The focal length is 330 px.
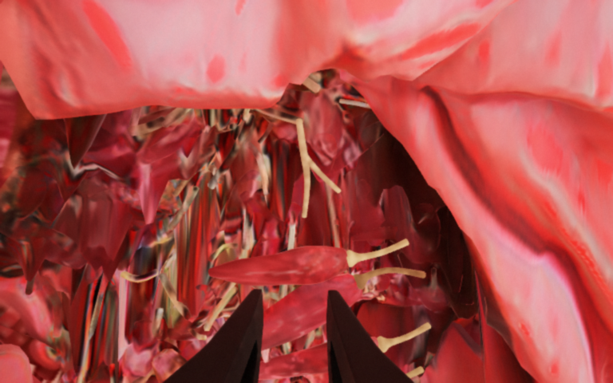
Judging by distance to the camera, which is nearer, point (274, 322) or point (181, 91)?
point (181, 91)

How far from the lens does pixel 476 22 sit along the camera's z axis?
111 millimetres

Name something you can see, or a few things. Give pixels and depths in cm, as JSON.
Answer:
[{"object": "red chili", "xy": [270, 268], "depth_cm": 19.2}, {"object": "forked tan stalk", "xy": [304, 159], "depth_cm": 18.9}]

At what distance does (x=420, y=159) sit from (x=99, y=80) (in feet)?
0.457

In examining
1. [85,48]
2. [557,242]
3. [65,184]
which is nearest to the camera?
[85,48]

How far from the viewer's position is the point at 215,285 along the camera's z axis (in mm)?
201

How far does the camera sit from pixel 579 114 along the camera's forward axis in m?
0.141

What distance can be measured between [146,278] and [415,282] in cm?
18.8

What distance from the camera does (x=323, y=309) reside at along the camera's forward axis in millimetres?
202

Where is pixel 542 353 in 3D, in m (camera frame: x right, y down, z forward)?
(0.098, 0.068, 0.137)

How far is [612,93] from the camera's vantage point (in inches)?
4.74

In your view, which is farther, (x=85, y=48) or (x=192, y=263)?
(x=192, y=263)

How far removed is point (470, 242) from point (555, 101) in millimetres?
74

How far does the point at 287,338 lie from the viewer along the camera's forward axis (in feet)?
0.680

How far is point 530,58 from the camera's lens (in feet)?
0.413

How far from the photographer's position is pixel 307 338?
0.762ft

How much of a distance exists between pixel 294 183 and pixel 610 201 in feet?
0.530

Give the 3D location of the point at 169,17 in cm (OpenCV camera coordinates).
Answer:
(-4.9, -6.2, 11.7)
